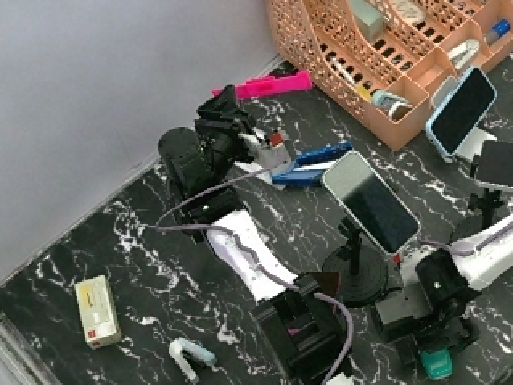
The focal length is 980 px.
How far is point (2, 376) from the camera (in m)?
1.624
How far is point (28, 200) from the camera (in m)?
1.644
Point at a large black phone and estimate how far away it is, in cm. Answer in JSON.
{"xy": [357, 198], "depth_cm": 136.3}
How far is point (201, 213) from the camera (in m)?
1.351
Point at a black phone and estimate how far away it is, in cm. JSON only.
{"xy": [455, 118], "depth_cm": 164.3}
